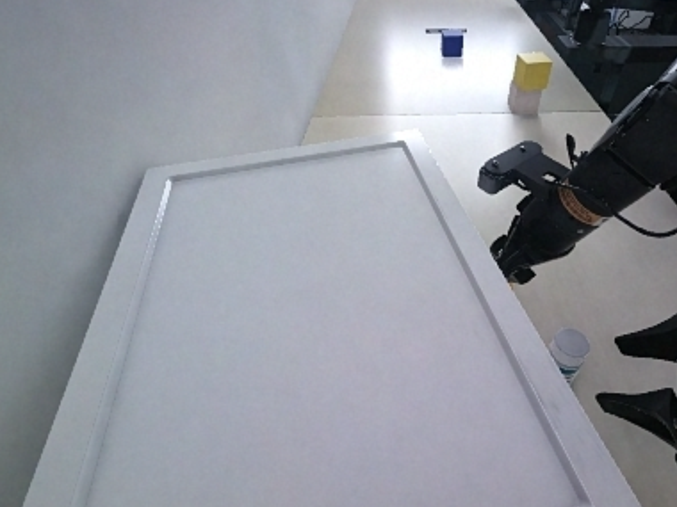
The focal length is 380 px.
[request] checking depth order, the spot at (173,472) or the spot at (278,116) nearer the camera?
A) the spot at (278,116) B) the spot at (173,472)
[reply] B)
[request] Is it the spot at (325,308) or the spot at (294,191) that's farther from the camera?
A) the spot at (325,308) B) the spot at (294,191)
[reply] B)
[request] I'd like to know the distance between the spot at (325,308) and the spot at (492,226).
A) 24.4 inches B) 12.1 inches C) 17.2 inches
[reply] C)
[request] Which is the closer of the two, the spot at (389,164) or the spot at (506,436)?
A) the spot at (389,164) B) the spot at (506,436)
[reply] B)
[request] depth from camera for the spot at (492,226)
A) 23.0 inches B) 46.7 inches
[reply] A)
